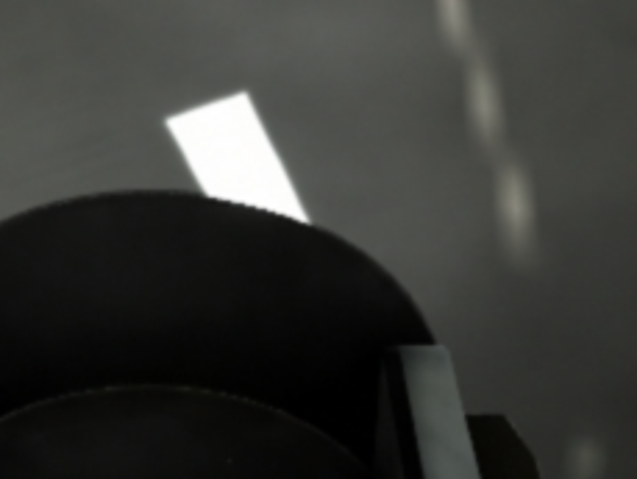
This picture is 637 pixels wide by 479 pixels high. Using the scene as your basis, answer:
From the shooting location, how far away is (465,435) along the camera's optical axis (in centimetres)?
9.5

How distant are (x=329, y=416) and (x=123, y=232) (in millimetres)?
27

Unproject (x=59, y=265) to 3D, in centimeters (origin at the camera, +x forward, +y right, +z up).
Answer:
(9.4, -2.4, -0.2)

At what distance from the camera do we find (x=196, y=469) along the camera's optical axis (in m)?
0.084

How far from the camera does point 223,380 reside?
0.095 m

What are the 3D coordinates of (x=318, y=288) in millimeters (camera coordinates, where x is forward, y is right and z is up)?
(98, 0, -5)

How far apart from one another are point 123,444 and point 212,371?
14 mm

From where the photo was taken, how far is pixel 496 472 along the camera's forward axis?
9.7 centimetres

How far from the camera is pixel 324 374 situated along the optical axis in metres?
0.101

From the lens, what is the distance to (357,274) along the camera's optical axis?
0.100m

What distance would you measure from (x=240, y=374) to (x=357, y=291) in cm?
1.4

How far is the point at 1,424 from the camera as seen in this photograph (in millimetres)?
86

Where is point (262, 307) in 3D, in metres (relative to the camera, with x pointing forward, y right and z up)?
(0.097, -0.005, -0.006)

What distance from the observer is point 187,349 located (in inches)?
3.75

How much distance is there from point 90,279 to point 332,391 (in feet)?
0.084

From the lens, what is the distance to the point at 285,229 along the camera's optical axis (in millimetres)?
96

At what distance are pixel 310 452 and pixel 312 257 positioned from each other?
0.019 meters

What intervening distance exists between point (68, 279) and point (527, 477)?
4.5 centimetres
